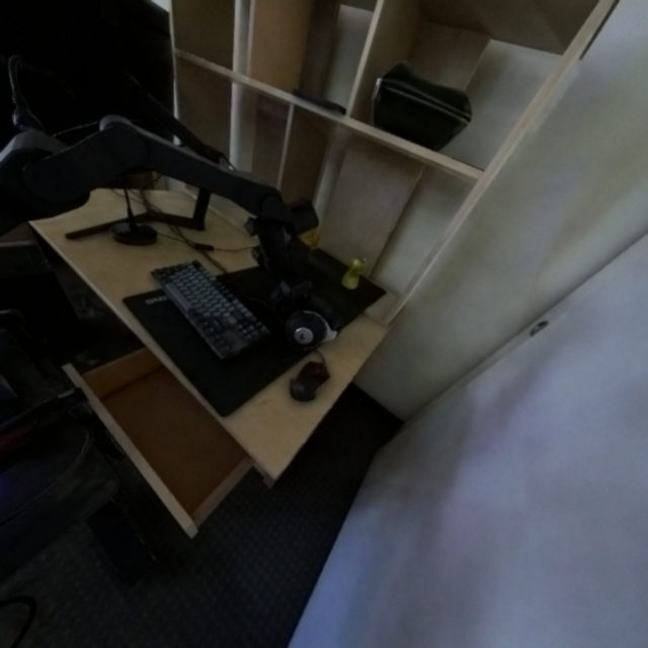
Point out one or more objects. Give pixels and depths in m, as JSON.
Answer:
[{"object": "headphones", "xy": [316, 326], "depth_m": 0.539}, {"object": "black zipped case", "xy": [436, 107], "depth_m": 0.508}, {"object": "yellow can", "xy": [361, 265], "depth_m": 0.801}]

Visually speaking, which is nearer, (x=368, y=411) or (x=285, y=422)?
(x=285, y=422)

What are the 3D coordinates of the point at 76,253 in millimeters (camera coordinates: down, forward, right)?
(-189, 586, -666)

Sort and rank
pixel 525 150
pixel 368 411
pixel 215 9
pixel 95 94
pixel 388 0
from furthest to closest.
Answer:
pixel 368 411, pixel 215 9, pixel 525 150, pixel 95 94, pixel 388 0

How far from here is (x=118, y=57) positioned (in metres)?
0.557

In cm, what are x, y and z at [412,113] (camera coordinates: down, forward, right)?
(-50.9, 52.8, 21.5)

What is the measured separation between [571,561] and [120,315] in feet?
2.780

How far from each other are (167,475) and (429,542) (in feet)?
1.843

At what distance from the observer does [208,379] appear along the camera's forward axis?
0.449m

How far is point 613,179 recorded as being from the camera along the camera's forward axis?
57.1cm

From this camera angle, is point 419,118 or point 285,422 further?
point 419,118

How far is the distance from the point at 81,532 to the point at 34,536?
0.769 meters

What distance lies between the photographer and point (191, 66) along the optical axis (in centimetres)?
86.5

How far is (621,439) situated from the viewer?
0.941 ft

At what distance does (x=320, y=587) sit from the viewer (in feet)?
2.466

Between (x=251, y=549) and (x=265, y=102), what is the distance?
1.796 m

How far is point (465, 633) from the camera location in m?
0.299

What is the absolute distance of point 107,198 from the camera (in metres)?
0.833
